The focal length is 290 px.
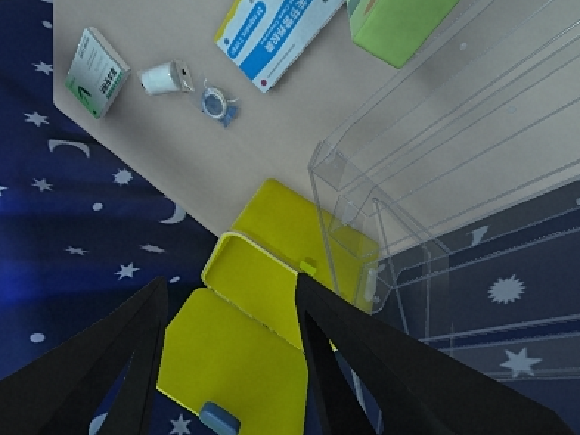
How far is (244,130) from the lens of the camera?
15.72 inches

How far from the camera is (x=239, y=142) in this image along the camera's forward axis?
0.413 metres

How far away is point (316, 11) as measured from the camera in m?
0.275

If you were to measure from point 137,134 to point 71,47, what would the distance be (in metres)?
0.154

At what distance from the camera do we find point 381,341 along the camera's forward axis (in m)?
0.068

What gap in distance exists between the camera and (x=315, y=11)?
275 mm

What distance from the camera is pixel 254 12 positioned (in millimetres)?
287

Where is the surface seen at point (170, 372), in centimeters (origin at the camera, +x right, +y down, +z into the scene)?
(-14.6, 18.2, 32.2)

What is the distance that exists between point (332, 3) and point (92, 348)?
1.029 feet

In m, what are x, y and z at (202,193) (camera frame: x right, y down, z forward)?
(-0.166, -0.043, 0.505)

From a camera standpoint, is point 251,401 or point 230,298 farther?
point 230,298

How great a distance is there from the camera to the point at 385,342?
67 mm

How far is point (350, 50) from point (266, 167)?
0.589ft

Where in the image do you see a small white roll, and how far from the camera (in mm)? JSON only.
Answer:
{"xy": [160, 77], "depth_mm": 353}

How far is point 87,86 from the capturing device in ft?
1.332

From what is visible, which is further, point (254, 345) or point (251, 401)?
point (254, 345)

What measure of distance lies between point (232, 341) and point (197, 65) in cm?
37.5

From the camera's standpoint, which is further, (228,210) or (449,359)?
(228,210)
